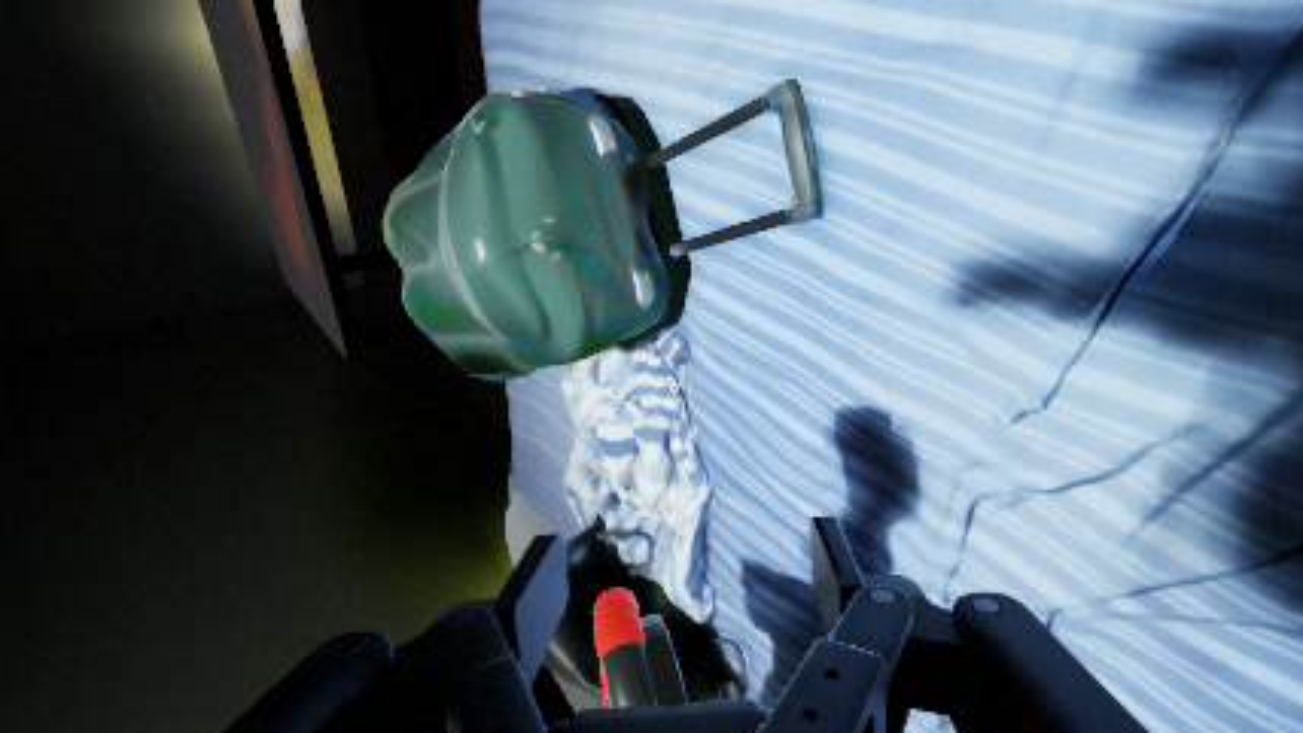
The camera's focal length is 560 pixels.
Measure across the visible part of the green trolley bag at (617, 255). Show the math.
Actual span ~ 29.9 cm
Edges: (575, 100), (642, 343)
Span in pixels = sqrt((642 - 575)**2 + (343 - 100)**2) = 252 px
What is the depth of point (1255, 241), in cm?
33.1
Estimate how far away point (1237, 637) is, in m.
0.398
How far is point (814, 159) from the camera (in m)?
0.506
